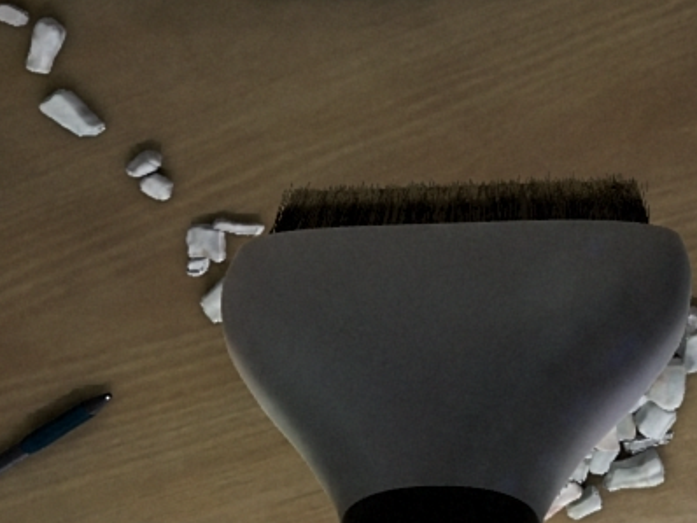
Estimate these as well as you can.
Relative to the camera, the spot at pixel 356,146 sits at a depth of 0.396 m.
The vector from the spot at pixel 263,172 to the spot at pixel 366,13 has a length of 0.099 m.
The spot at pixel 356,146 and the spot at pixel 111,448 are 0.223 m apart.
